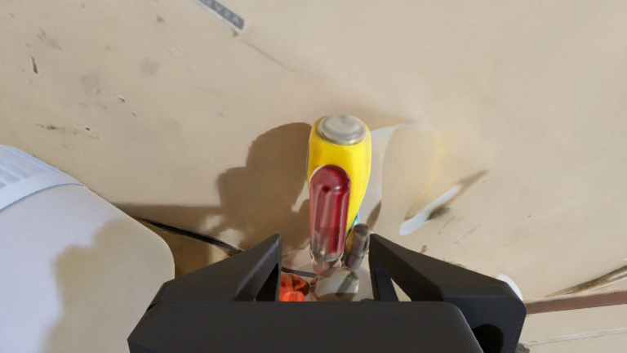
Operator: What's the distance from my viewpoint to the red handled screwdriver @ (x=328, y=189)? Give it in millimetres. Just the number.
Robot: 152
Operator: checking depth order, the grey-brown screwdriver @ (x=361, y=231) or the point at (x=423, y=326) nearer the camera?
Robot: point at (x=423, y=326)
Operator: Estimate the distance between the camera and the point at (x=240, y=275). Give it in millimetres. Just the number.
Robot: 88
